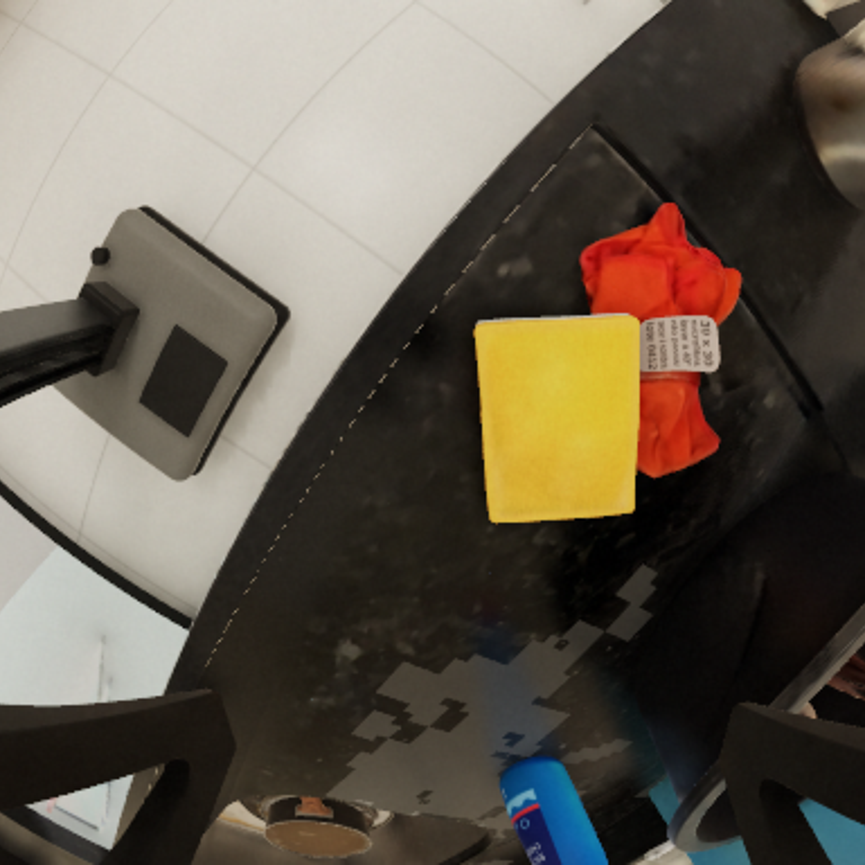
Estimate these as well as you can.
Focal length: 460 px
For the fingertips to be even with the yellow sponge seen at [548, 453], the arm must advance 16.6 centimetres.
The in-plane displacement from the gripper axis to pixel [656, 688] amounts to 12.2 centimetres to the right and 15.2 centimetres down.
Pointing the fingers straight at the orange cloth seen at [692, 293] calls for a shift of 10.2 centimetres to the right and 11.7 centimetres up.
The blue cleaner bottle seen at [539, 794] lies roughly 36.9 centimetres from the fingertips.
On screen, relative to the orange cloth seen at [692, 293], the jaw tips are lower.
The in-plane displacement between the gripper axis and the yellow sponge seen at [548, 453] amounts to 2.8 centimetres to the right and 3.5 centimetres up.
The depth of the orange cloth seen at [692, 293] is 21.5 centimetres.
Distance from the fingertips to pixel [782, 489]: 33.4 centimetres.
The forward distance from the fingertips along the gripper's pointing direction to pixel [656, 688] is 23.1 centimetres.
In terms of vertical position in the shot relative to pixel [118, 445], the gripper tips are further down.
